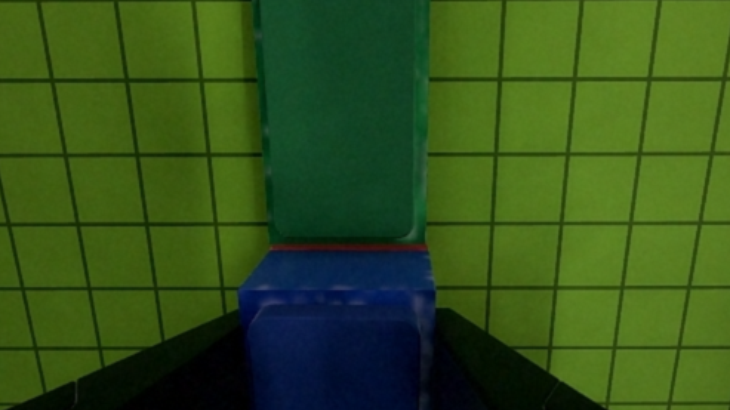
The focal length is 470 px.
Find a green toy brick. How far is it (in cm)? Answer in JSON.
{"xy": [344, 102], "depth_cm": 8.4}
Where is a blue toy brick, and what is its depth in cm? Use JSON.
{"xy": [333, 344], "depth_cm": 7.3}
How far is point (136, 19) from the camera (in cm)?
9.9
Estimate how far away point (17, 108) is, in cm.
10.4
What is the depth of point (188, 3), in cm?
9.8
